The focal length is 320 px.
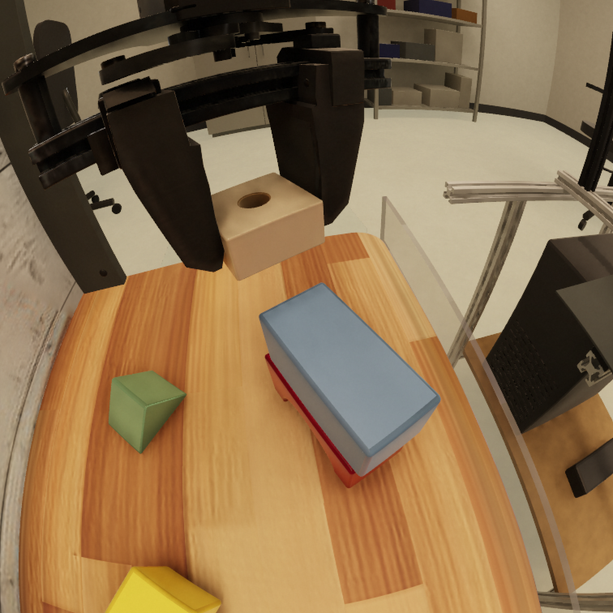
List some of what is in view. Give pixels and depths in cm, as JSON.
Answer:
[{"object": "green triangle", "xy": [139, 410], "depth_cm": 12.7}, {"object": "blue block", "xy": [364, 405], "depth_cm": 8.2}, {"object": "beige block", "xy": [289, 216], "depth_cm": 8.1}]

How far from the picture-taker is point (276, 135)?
0.087 m

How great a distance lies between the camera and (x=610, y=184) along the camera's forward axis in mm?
1030

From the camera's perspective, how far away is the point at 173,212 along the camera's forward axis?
0.066 meters

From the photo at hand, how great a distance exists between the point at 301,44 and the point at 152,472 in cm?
17.3

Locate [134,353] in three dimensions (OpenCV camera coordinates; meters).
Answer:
(-0.103, 0.029, 0.171)

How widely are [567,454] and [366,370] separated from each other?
60.1 cm

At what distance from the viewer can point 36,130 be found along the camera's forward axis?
0.140 feet

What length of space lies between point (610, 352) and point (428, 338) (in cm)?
11.5

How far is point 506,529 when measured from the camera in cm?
9.2

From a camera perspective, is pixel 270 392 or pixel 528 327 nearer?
pixel 270 392

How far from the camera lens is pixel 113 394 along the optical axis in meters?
0.135

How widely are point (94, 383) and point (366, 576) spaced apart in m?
0.173

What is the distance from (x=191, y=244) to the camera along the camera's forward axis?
7.5cm

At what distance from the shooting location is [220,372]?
0.160 metres

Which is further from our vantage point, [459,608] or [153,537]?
[153,537]

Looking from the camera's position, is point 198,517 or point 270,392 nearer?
point 198,517

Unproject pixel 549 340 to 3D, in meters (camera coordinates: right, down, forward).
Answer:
(0.337, 0.047, 0.352)
